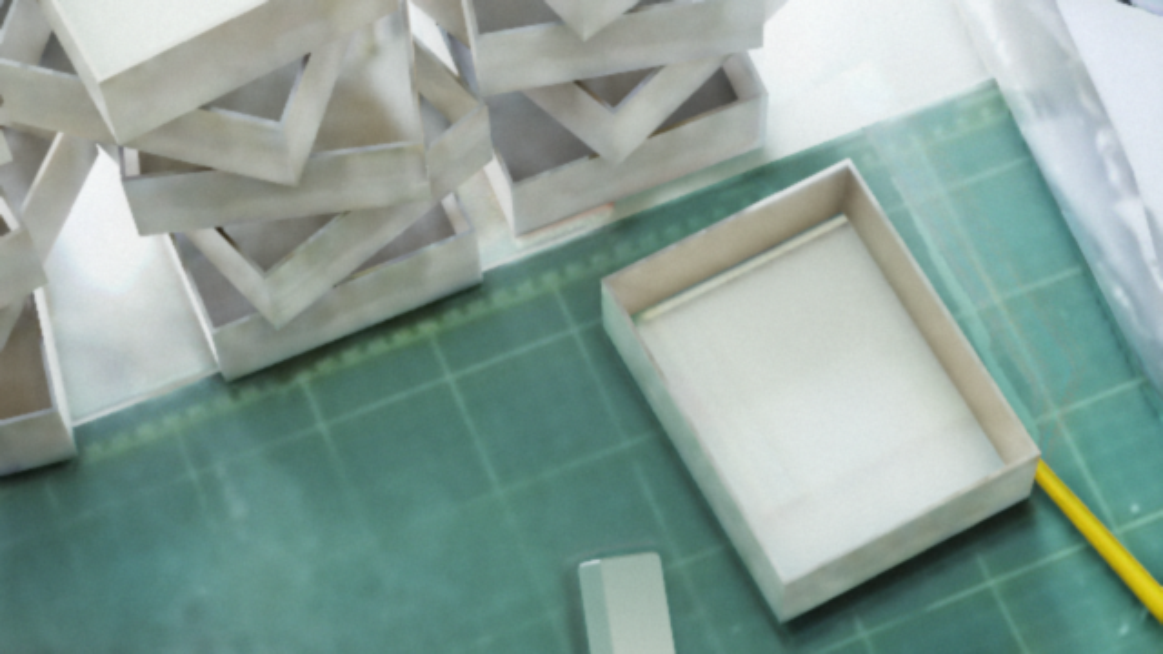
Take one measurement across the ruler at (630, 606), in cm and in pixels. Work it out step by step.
True size ≈ 2.9 cm
Edge pixels: (585, 613), (666, 601)
Apparent size = sqrt((666 - 585)^2 + (613 - 601)^2) = 82 px
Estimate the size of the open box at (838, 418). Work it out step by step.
True size ≈ 14.1 cm
Edge pixels: (720, 220), (919, 553)
Apparent size = sqrt((919 - 720)^2 + (553 - 220)^2) = 388 px
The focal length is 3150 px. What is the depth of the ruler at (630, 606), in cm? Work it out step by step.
Depth = focal length * true size / apparent size = 3150 * 2.9 / 82 = 111.4 cm
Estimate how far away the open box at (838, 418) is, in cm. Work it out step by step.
Depth = focal length * true size / apparent size = 3150 * 14.1 / 388 = 114.5 cm
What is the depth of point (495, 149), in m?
1.160
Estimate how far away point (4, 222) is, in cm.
110.2
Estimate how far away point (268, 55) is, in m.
1.026
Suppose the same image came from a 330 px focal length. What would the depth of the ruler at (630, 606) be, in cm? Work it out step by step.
Depth = focal length * true size / apparent size = 330 * 2.9 / 82 = 11.7 cm
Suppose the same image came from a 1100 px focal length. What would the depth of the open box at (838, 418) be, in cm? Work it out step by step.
Depth = focal length * true size / apparent size = 1100 * 14.1 / 388 = 40.0 cm
